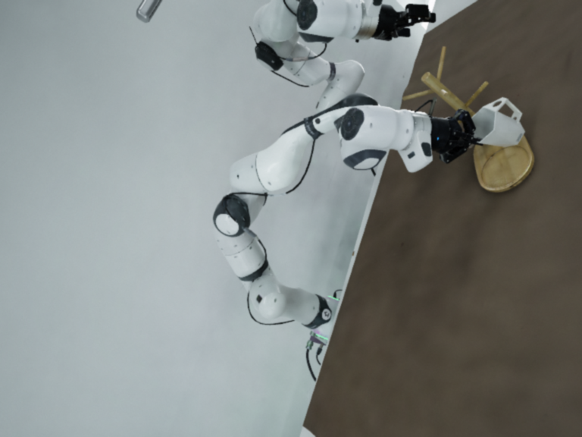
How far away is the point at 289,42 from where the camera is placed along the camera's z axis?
50.17 inches

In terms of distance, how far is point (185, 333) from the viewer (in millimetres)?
1578

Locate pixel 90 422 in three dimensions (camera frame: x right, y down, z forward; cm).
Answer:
(-73.8, 74.9, 138.0)

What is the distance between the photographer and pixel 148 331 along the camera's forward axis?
1507 mm

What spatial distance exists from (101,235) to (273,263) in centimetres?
76.2

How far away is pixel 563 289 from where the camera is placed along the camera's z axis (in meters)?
0.728

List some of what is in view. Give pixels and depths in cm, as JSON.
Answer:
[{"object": "white cup", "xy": [496, 122], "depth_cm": 84.8}]

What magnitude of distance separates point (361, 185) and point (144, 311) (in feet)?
4.262

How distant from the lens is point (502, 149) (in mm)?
984

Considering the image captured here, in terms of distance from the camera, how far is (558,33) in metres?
1.015

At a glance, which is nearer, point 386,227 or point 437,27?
point 386,227

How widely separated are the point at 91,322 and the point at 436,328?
4.004 ft

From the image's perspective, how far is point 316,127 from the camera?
93.1 centimetres

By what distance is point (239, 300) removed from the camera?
67.29 inches

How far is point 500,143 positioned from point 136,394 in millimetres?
1514

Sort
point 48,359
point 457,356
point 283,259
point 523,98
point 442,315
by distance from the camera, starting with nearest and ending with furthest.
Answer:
point 457,356
point 442,315
point 523,98
point 48,359
point 283,259

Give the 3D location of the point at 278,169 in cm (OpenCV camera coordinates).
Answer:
(-3.1, -12.2, 93.4)

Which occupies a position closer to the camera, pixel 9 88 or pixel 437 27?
pixel 9 88
